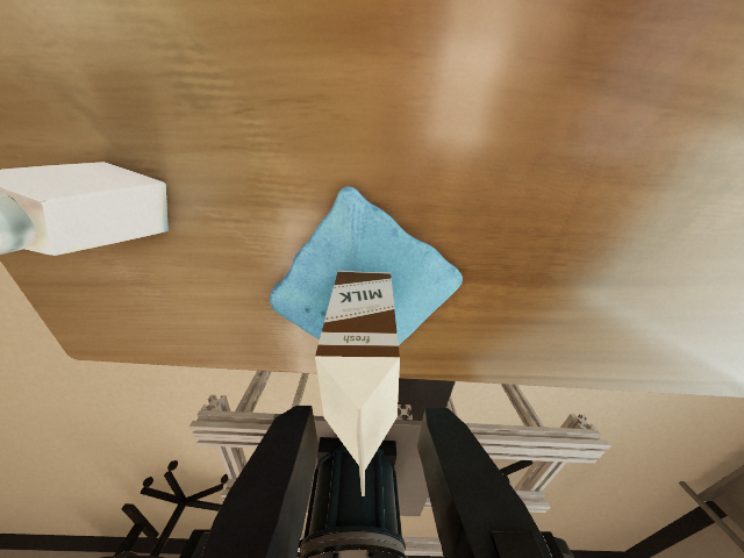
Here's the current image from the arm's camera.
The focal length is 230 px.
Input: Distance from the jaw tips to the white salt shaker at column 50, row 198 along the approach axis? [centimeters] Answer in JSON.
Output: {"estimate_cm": 4.0}
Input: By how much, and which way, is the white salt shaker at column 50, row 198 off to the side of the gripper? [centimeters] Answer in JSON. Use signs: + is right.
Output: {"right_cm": -13.2}
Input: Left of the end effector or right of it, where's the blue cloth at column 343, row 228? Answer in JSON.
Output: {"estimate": "left"}
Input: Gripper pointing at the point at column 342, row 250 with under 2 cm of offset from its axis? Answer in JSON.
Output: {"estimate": false}
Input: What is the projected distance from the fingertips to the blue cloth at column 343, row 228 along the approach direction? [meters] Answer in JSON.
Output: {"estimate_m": 0.090}
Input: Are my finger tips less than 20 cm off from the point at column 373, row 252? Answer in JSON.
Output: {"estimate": true}
